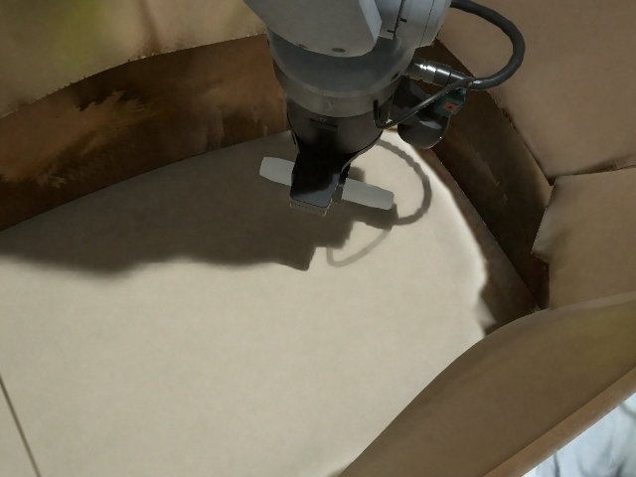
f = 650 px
Would the light grey tube located at <369, 194> be farther from the viewpoint than the surface at <427, 416>? Return a boolean. -> True
Where along the depth axis is the surface at <330, 432>, counting from the camera? Reply in plain English. -> From the viewpoint of this photo, the surface at <330, 432> is 48.4 cm away.
Along the viewing direction, how far away is the surface at <39, 196>? Reply in plain English. -> The camera sees the surface at <39, 196> at a depth of 51.4 cm.
depth of the surface at <423, 134>
Reply in plain English. -> The distance from the camera to the surface at <423, 134> is 40.6 cm.
Depth to the surface at <260, 394>, please. Reply in plain English. -> The estimated depth of the surface at <260, 394> from the camera is 49.0 cm.
